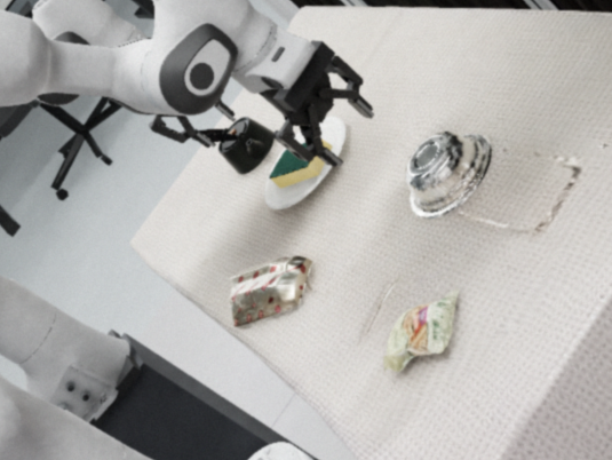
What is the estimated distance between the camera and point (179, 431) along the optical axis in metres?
1.762

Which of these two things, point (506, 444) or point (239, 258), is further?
point (239, 258)

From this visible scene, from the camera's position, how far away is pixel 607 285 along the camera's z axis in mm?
1038

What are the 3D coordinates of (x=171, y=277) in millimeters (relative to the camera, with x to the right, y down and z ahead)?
(-232, 81, 1807)

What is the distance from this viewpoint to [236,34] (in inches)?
50.59

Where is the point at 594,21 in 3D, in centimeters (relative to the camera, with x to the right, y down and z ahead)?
(35.7, -25.8, 131.3)

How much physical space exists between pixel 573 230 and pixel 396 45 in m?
0.653

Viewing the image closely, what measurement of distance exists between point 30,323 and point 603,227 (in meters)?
0.926

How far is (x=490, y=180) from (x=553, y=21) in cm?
25.2

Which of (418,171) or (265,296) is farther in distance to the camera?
(265,296)

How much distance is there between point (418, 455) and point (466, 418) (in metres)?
0.066

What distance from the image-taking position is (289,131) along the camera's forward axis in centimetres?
139.3

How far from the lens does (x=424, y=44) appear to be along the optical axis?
5.303 feet

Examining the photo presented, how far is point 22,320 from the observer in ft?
5.341

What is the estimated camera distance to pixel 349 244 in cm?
144.1

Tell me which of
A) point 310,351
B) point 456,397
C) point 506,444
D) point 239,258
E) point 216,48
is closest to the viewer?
point 506,444

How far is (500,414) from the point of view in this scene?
3.424 ft
